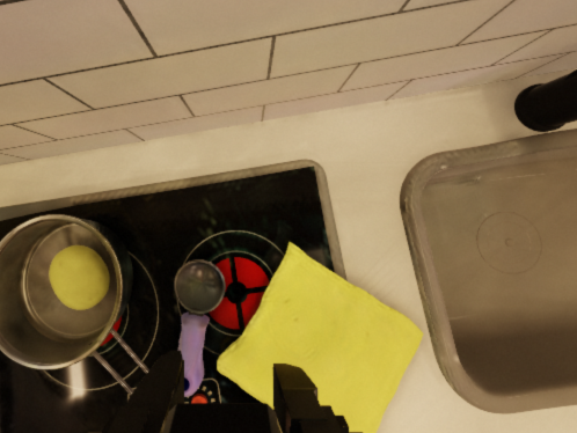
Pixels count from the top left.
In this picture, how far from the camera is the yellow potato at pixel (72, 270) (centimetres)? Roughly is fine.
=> Around 15 centimetres
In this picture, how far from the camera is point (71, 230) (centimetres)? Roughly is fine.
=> Around 18 centimetres
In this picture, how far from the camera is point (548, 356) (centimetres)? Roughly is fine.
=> Around 27 centimetres
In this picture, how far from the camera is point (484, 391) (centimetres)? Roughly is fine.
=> Around 24 centimetres
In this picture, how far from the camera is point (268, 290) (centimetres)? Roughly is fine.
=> Around 20 centimetres
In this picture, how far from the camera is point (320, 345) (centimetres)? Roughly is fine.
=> Around 21 centimetres
